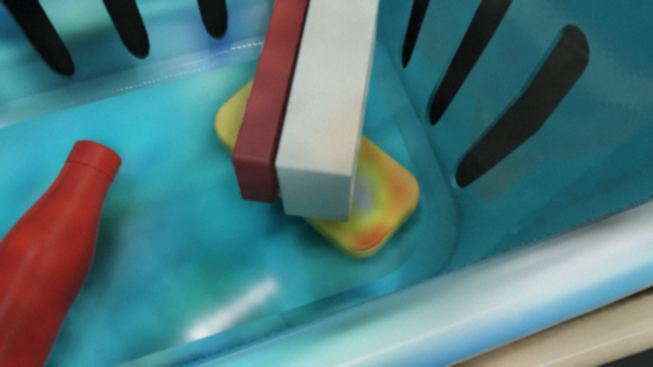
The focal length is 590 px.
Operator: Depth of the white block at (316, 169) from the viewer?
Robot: 161 mm
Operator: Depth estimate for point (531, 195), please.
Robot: 149 mm
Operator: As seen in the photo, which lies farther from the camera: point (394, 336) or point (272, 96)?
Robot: Point (272, 96)
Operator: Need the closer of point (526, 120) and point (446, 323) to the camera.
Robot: Point (446, 323)
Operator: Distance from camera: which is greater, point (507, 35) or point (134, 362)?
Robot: Point (134, 362)
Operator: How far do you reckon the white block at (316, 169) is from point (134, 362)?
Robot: 87 mm
